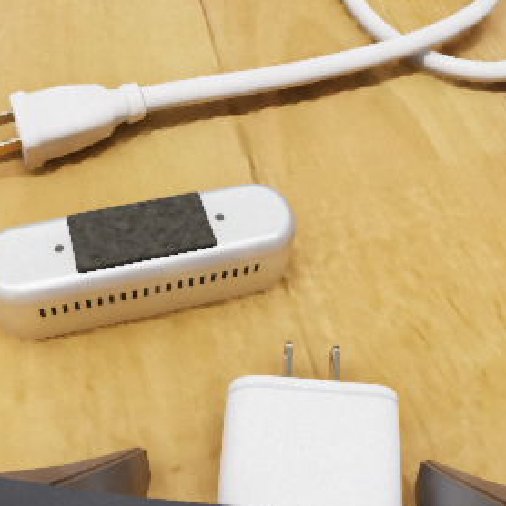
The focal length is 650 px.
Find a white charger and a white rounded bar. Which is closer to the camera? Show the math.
White charger: at (281, 448), depth ≈ 13.8 cm
White rounded bar: at (33, 272), depth ≈ 15.9 cm
Depths: 13.8 < 15.9
Closer to the camera: white charger
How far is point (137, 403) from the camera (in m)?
0.167
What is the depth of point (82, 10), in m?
0.277
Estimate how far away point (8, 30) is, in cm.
26.2
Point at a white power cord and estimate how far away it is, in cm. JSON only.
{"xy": [50, 110], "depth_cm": 20.5}
